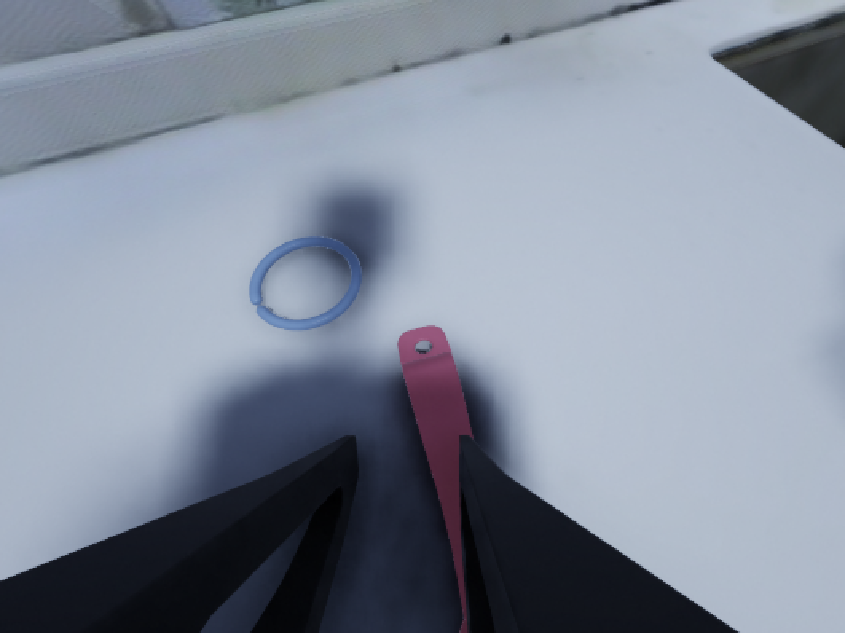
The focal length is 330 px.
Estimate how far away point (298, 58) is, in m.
0.180
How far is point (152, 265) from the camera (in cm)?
14.3
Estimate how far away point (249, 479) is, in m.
0.107
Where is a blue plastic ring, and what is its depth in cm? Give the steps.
Position in the image: (332, 316)
Edges: (250, 283), (361, 283)
Size in pixels = 361 − 250 = 111 px
Actual size ≈ 4.4 cm
Distance from the camera = focal length × actual size / size in pixels = 330 × 4.4 / 111 = 13.1 cm
